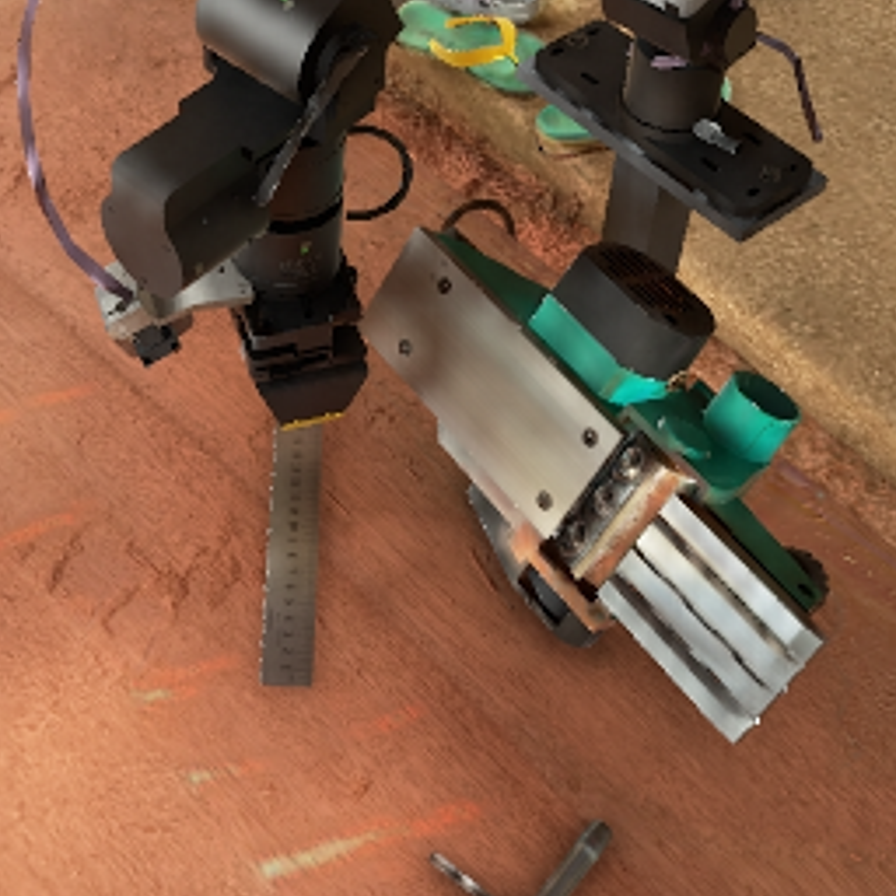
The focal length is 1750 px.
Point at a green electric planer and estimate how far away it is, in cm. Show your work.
Position in the image: (526, 383)
Endpoints: (413, 234), (810, 664)
Apparent size = √((810 − 413)² + (664 − 234)²) = 585 px
Actual size ≈ 30.2 cm
Distance from the camera = focal length × actual size / apparent size = 1750 × 30.2 / 585 = 90.3 cm
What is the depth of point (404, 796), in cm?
86.3
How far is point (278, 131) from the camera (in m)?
0.799
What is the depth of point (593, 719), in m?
0.890
